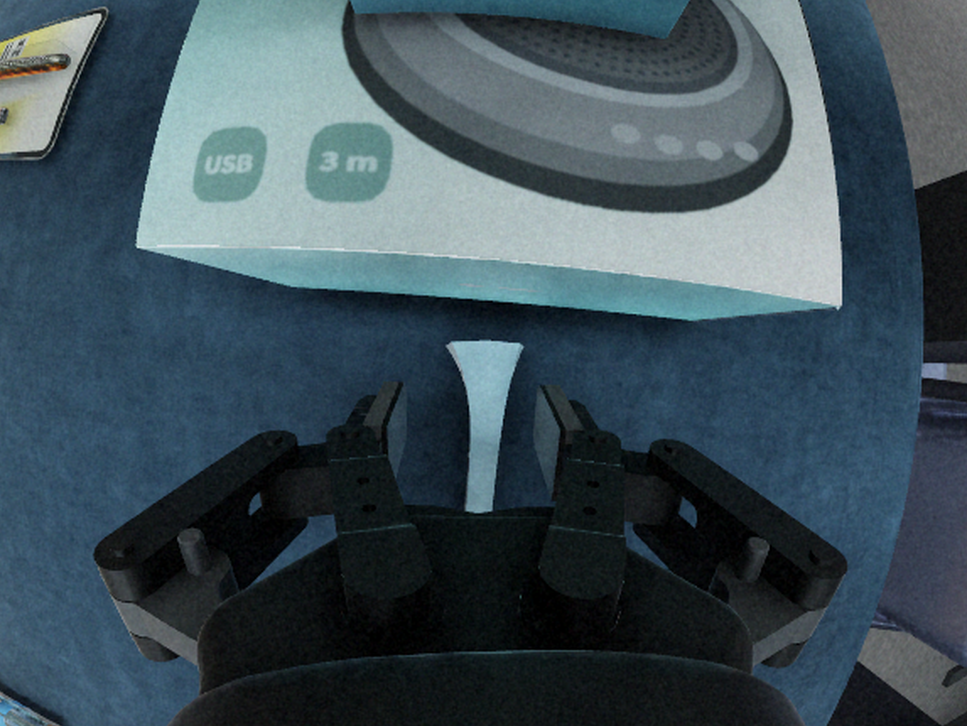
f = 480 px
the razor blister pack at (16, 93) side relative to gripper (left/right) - Left.
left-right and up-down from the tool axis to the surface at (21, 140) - Left 26.0 centimeters; up 13.1 centimeters.
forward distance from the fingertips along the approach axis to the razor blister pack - 7.2 centimeters.
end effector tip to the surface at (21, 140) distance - 29.8 centimeters.
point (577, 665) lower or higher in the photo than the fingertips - Lower.
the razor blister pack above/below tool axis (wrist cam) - Up 16.9 centimeters.
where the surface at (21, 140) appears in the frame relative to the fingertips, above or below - Above.
